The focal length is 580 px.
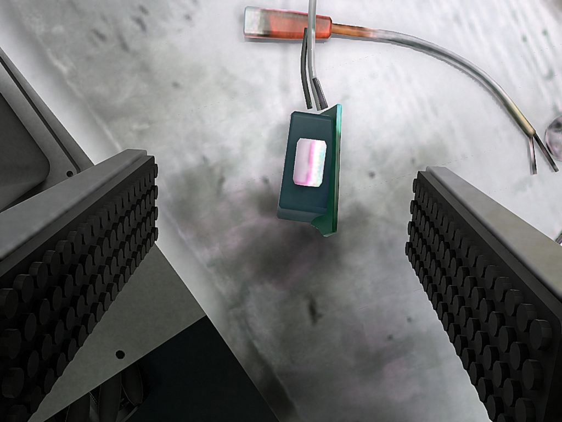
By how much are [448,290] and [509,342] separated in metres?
0.026

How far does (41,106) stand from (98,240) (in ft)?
1.791

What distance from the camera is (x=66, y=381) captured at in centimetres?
61.9

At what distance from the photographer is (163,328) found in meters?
0.613

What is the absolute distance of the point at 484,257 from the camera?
8.0cm

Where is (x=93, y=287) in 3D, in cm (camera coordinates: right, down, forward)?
(-2.9, 1.2, 9.0)

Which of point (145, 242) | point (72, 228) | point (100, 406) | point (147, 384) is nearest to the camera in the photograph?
point (72, 228)

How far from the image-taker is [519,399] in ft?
0.213

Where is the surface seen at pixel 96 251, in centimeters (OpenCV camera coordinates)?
(-2.8, 0.6, 8.9)

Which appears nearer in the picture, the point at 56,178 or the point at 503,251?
the point at 503,251

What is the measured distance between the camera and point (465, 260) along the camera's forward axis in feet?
0.297

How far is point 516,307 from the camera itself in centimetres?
6.8

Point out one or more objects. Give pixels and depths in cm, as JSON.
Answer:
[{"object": "green board", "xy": [319, 179], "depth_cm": 14.8}]

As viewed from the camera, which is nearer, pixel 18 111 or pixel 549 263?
pixel 549 263

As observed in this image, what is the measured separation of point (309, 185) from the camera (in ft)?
0.484

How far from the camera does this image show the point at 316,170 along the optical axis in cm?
14.7

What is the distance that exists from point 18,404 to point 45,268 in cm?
1.6
